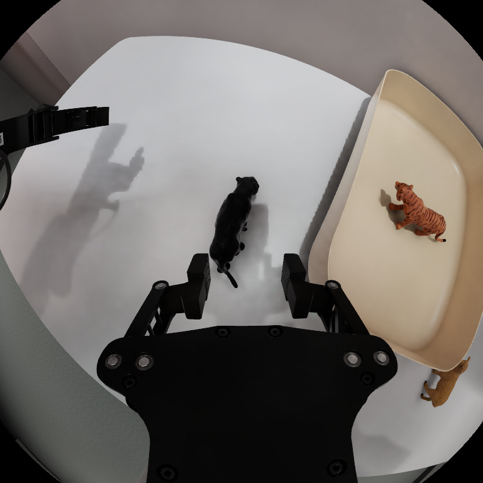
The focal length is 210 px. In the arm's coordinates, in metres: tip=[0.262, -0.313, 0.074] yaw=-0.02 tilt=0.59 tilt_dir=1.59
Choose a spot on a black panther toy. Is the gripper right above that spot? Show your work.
Black panther toy: pixel (224, 231)
Spot straight below the gripper: (246, 270)
Offset right in the image ~ -0.017 m
Offset up in the image ~ 0.031 m
Image right, in the arm's axes = (cos(yaw), sin(yaw)) = (cos(-0.02), sin(-0.02)) = (1.000, -0.020)
Image up, in the arm's axes = (-sin(yaw), cos(yaw)) = (0.020, 1.000)
Move = offset right * image right + offset up * image up = -0.017 * (1.000, -0.020) + 0.031 * (0.020, 1.000) = (-0.016, 0.031) m
Target = tip + move = (0.262, -0.313) + (-0.016, 0.031) = (0.246, -0.282) m
Distance to move = sqrt((-0.016)**2 + 0.031**2) = 0.035 m
Lined up (within 0.02 m)? 0.035 >= 0.02, so no
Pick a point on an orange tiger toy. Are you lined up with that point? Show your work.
Orange tiger toy: pixel (412, 215)
Spot straight below the gripper: (246, 270)
Offset right in the image ~ 0.181 m
Offset up in the image ~ 0.052 m
Image right, in the arm's axes = (cos(yaw), sin(yaw)) = (cos(-0.02), sin(-0.02)) = (1.000, -0.020)
Image up, in the arm's axes = (-sin(yaw), cos(yaw)) = (0.020, 1.000)
Move = offset right * image right + offset up * image up = 0.181 * (1.000, -0.020) + 0.052 * (0.020, 1.000) = (0.182, 0.048) m
Target = tip + move = (0.262, -0.313) + (0.182, 0.048) = (0.444, -0.265) m
Distance to move = sqrt(0.182**2 + 0.048**2) = 0.188 m
Lined up (within 0.02 m)? 0.188 >= 0.02, so no
